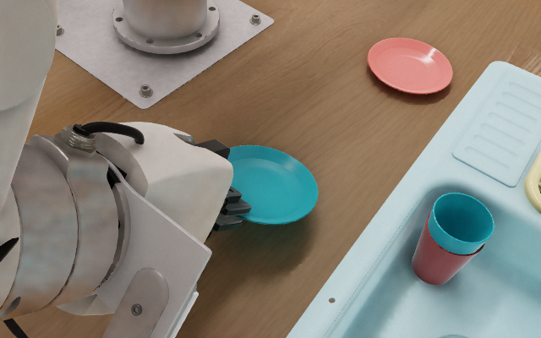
The estimated depth of the pink plate at 395,68 from the camera is 61.5 centimetres.
Of the spot at pixel 61,285 and the red cup at 428,269, the one sitting further away is the red cup at 428,269.
In camera coordinates, the teal cup at 472,222 has a depth of 37.4 centimetres.
By my estimate, the spot at pixel 483,269 is 40.8 centimetres from the camera.
By my estimate, the spot at pixel 208,202 is 32.1 centimetres from the camera.
From the viewpoint of this photo, the spot at pixel 20,81 is 16.3 centimetres away.
The spot at pixel 481,258 is at a depth of 41.0 centimetres.
Relative to the camera, the spot at pixel 301,204 sits at a depth of 45.0 centimetres.
